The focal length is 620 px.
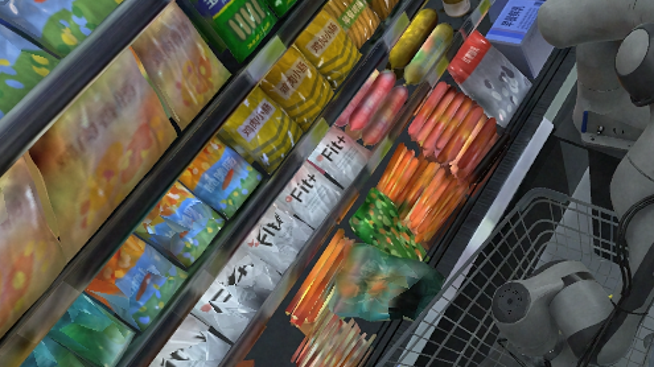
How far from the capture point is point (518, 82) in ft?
5.781

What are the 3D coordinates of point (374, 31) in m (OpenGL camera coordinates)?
(0.107, 0.341, -1.371)

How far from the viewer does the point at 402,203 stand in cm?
157.4

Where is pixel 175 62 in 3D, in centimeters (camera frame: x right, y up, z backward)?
(-24.3, 19.4, -100.2)

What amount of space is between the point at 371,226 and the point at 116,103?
765 mm

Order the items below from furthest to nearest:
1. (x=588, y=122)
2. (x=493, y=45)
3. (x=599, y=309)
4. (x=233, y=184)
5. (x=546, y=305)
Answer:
1. (x=493, y=45)
2. (x=588, y=122)
3. (x=233, y=184)
4. (x=546, y=305)
5. (x=599, y=309)

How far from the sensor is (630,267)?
2.880 feet

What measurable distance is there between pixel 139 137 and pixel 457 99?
0.971m

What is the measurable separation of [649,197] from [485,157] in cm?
78.3

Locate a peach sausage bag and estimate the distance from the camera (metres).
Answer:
(190, 90), 1.027 metres

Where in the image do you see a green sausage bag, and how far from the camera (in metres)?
(227,5), 1.041 metres

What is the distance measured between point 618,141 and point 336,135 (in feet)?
2.077

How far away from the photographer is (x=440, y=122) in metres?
1.655

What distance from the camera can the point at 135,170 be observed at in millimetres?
991

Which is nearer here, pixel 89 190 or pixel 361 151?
pixel 89 190

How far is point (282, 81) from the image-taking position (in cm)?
121.8

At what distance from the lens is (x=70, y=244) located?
0.953m

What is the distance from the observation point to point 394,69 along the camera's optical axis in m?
1.551

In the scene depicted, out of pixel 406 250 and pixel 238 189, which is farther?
pixel 406 250
